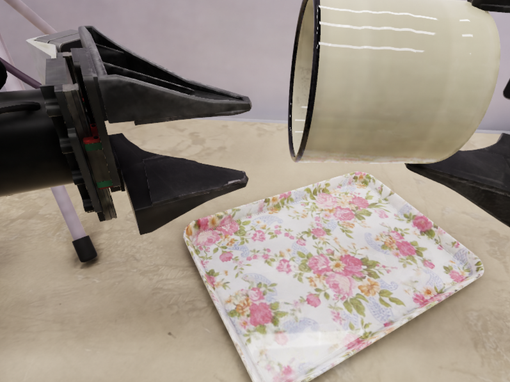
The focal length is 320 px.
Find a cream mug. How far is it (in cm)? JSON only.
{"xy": [359, 68], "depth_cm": 13.4}
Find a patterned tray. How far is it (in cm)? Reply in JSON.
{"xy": [308, 254], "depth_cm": 37.0}
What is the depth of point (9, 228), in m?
0.378
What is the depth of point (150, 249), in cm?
36.7
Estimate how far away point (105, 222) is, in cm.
39.6
